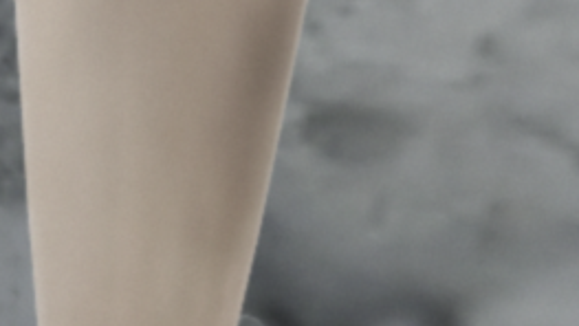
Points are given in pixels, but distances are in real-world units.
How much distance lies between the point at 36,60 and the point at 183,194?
0.061 ft

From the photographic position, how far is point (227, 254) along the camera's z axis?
66 millimetres

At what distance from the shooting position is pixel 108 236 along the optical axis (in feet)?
0.196

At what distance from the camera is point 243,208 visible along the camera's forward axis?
65 millimetres

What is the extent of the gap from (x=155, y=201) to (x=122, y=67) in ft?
0.043

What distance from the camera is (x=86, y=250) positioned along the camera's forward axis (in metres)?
0.061

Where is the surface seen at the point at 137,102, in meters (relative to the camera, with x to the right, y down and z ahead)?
(-0.013, -0.005, 0.054)

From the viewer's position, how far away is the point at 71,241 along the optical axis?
61mm

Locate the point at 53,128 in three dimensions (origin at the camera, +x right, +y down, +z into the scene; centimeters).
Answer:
(-2.2, -0.3, 5.7)

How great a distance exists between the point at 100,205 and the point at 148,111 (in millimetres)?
11

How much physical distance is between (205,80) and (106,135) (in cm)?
1.0

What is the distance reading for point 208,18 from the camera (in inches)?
2.08

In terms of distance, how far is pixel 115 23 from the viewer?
0.051m

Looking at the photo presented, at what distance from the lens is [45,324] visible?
70mm

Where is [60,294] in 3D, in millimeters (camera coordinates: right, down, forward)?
(-25, 14, 65)

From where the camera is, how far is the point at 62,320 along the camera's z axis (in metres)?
0.067
